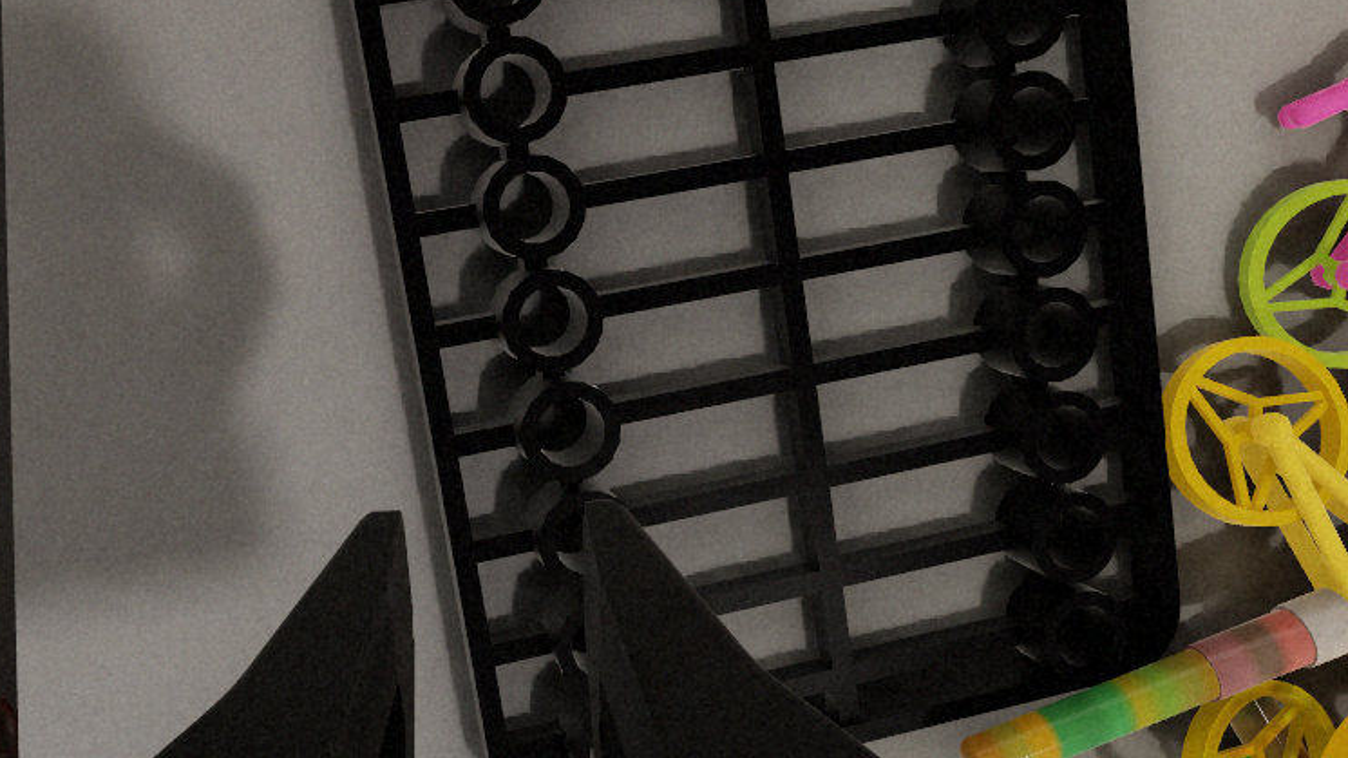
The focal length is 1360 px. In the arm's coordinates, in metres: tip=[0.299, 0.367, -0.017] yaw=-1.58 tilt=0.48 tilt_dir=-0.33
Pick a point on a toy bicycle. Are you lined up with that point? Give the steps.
Toy bicycle: pixel (1227, 668)
Spot straight below the gripper: (411, 425)
Offset right in the image ~ 0.111 m
Offset up in the image ~ -0.039 m
Image right, in the arm's axes = (cos(yaw), sin(yaw)) = (cos(-1.58), sin(-1.58)) = (-0.009, -1.000)
Image up, in the arm's axes = (-sin(yaw), cos(yaw)) = (1.000, -0.009)
Move = offset right * image right + offset up * image up = 0.111 * (-0.009, -1.000) + (-0.039) * (1.000, -0.009) = (-0.040, -0.111) m
New position = tip + move = (0.299, 0.367) + (-0.040, -0.111) = (0.259, 0.256) m
Length of the move = sqrt((-0.040)**2 + (-0.111)**2) = 0.118 m
Lined up (within 0.02 m)? 0.118 >= 0.02, so no
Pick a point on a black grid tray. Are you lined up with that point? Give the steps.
Black grid tray: pixel (1077, 659)
Spot straight below the gripper: (411, 425)
Offset right in the image ~ 0.095 m
Offset up in the image ~ -0.040 m
Image right, in the arm's axes = (cos(yaw), sin(yaw)) = (cos(-1.58), sin(-1.58)) = (-0.009, -1.000)
Image up, in the arm's axes = (-sin(yaw), cos(yaw)) = (1.000, -0.009)
Move = offset right * image right + offset up * image up = 0.095 * (-0.009, -1.000) + (-0.040) * (1.000, -0.009) = (-0.041, -0.095) m
New position = tip + move = (0.299, 0.367) + (-0.041, -0.095) = (0.258, 0.272) m
Length of the move = sqrt((-0.041)**2 + (-0.095)**2) = 0.103 m
Lined up (within 0.02 m)? 0.103 >= 0.02, so no
